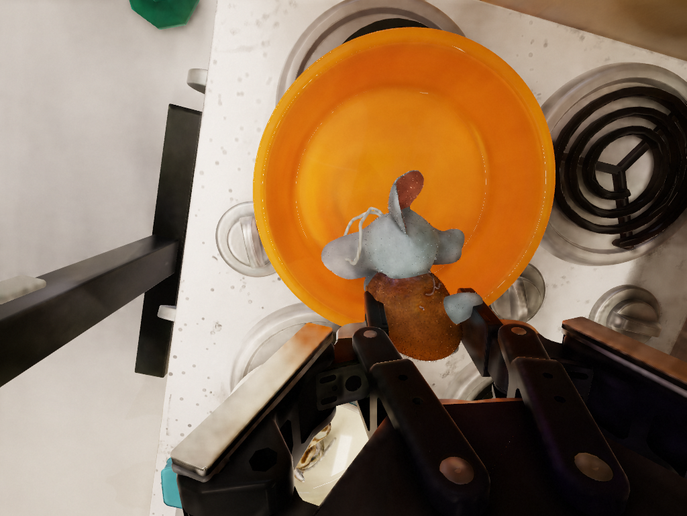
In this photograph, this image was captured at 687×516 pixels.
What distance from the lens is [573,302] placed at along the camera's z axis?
0.276m

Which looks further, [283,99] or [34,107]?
[34,107]

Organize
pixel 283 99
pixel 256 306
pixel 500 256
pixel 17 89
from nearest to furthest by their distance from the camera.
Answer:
pixel 283 99
pixel 500 256
pixel 256 306
pixel 17 89

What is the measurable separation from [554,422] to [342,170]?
0.178 m

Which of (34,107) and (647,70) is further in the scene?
(34,107)

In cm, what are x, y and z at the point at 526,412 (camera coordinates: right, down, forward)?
(4.5, 3.8, 8.9)

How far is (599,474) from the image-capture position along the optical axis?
65 mm

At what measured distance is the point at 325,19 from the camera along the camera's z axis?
0.215 meters

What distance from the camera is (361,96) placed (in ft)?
0.705

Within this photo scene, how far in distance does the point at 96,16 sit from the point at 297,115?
795mm

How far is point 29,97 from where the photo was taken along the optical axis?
0.736 metres

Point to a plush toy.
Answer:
(394,246)

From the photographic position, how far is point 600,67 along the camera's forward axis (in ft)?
0.772

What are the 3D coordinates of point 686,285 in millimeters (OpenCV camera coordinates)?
(262, 21, 278)

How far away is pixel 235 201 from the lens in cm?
24.7

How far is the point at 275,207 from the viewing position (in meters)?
0.204

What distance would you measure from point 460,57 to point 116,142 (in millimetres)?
804

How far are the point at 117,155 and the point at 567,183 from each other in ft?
2.744
